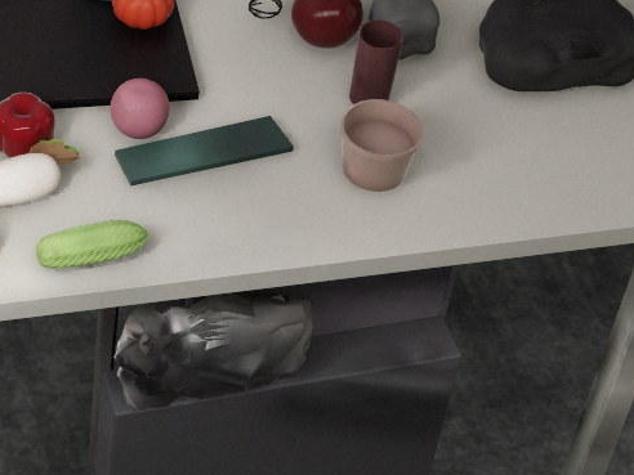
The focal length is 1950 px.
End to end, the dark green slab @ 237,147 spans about 0.2 m.
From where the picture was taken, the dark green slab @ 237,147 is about 2.3 m away.
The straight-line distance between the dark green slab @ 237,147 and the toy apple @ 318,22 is 0.2 m.
